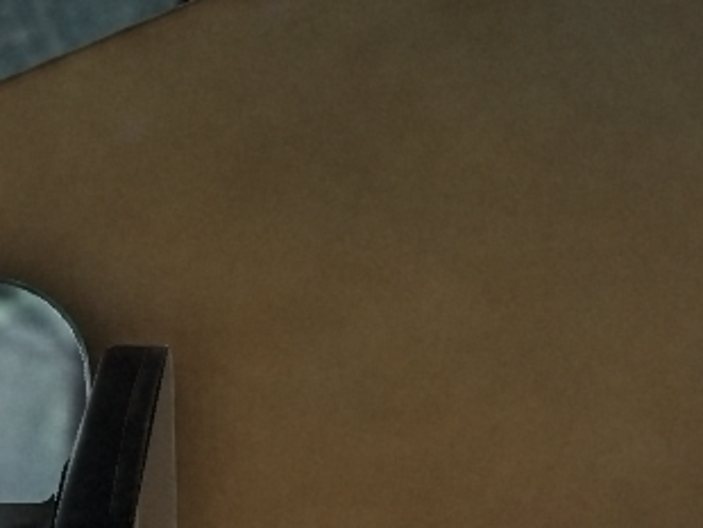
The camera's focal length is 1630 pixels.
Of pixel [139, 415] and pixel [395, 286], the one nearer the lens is pixel [139, 415].
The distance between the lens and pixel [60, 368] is 16.9cm.
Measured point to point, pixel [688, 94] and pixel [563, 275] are 2.3cm apart.
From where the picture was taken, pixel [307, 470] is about 17.6cm away.
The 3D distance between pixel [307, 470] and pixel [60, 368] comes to 2.9cm.
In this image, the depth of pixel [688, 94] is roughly 17.2cm.
